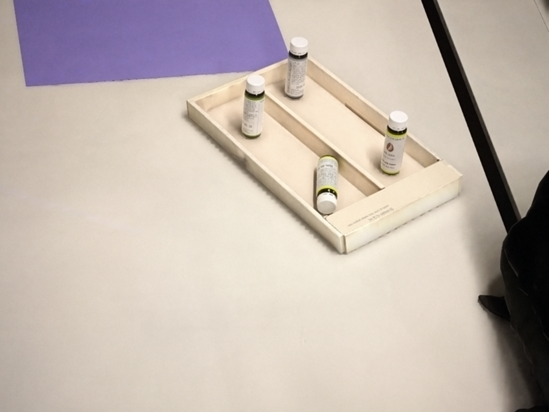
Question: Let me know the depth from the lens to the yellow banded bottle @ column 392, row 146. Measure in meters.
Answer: 1.7

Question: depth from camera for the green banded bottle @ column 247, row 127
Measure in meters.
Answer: 1.7

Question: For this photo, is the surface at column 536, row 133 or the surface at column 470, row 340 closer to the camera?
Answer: surface at column 470, row 340

